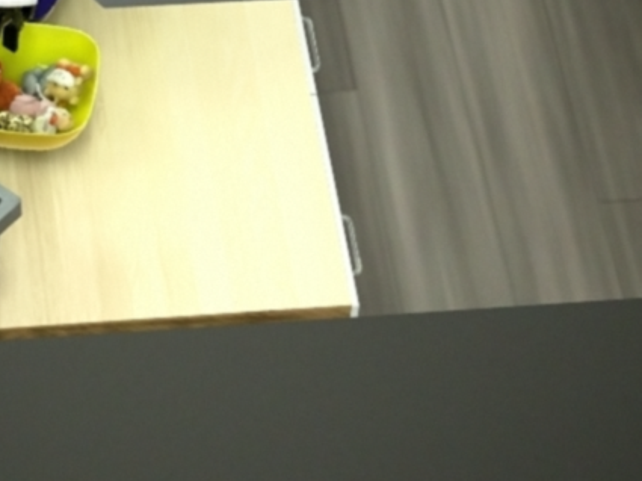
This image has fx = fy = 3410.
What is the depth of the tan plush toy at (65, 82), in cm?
457.2
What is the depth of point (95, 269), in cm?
437.8
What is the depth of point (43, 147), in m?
4.454
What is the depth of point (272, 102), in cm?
458.0
